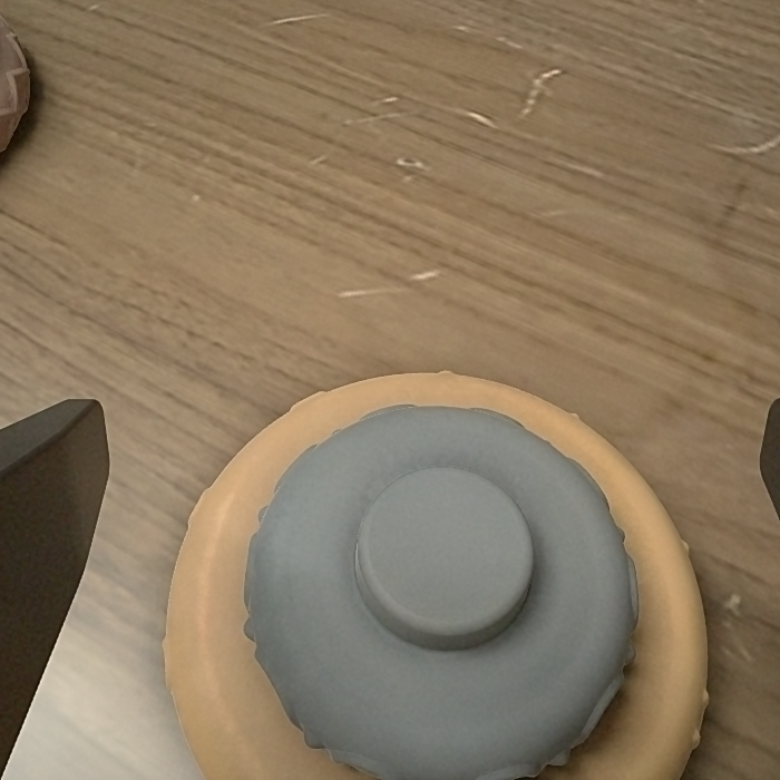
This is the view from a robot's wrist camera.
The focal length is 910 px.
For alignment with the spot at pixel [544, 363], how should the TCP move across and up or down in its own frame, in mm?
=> Right by 31 mm, down by 26 mm
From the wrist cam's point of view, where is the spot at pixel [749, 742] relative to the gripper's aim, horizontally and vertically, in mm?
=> Right by 59 mm, down by 70 mm
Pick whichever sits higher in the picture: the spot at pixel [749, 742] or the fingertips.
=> The fingertips
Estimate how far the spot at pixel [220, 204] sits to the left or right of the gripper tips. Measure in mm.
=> Left by 44 mm
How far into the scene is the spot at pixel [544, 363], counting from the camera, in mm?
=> 198 mm
